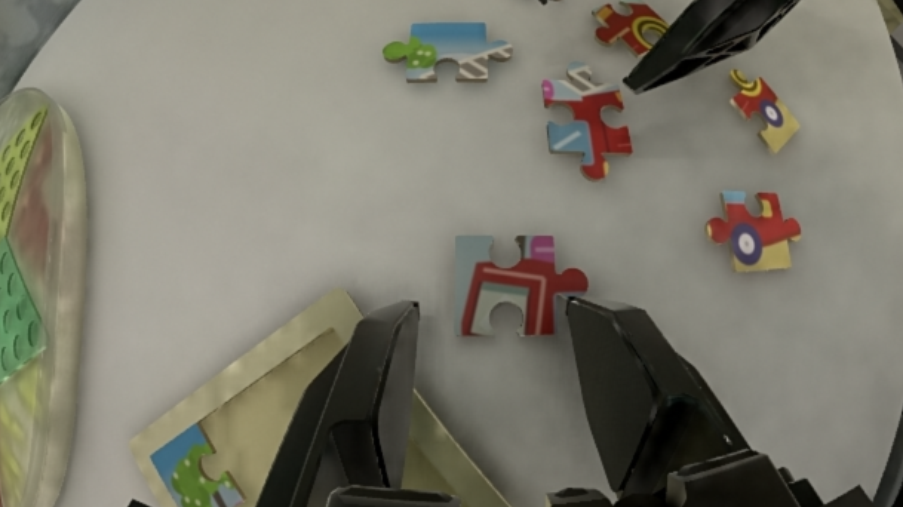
- lateral and vertical TCP move to point x=788, y=254 (cm; count left and down as positive): [-11, -1]
- fingertip offset to point x=733, y=122 (cm; count left and down and forward as positive): [-10, -5, 5]
- offset from gripper axis to point x=217, y=193 (cm; positive means left and down): [10, -2]
